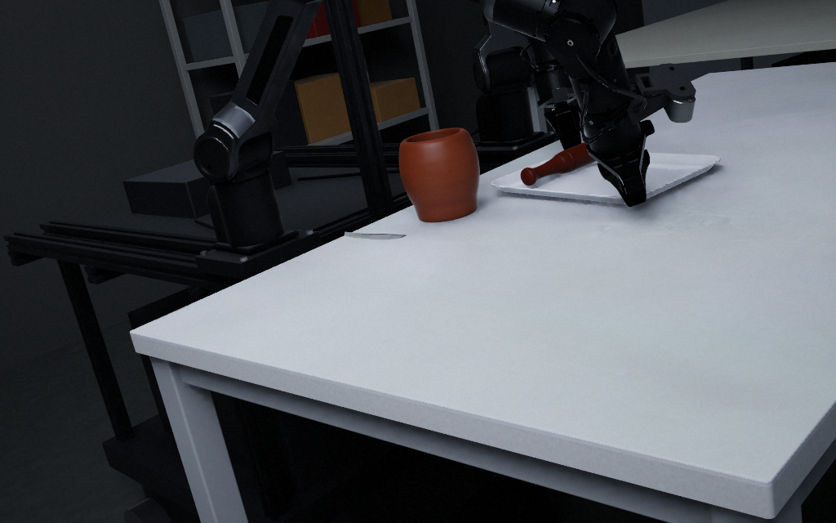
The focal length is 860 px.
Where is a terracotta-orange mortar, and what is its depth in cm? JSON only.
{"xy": [448, 169], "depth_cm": 107.6}
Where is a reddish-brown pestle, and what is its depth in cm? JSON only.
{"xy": [566, 158], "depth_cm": 118.1}
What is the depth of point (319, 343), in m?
0.79
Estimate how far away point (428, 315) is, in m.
0.80
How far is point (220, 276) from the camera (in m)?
1.11
